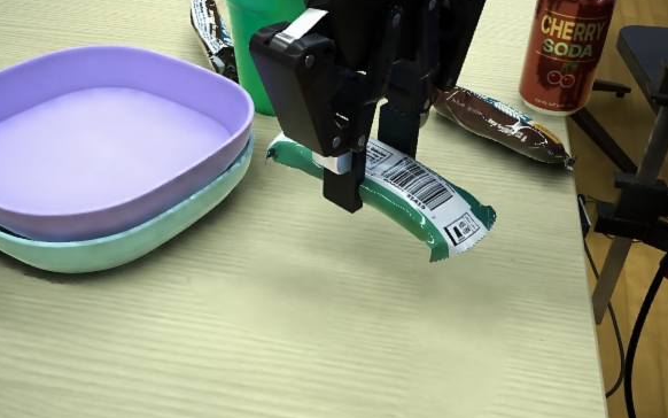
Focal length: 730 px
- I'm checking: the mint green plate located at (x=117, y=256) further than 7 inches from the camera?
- Yes.
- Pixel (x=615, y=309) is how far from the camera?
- 57 inches.
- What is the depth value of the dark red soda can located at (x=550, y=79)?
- 22 inches.
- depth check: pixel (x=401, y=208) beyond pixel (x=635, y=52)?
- No.
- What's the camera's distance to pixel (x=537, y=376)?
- 14 inches.
